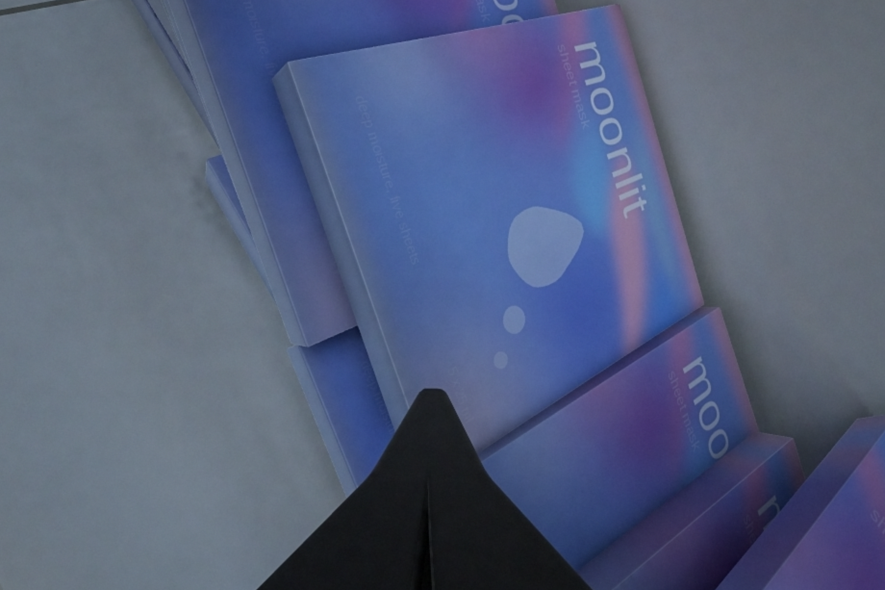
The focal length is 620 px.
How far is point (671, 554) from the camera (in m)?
0.220
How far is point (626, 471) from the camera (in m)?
0.240
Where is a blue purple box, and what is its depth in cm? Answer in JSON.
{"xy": [539, 238], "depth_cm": 23.7}
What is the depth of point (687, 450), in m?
0.258
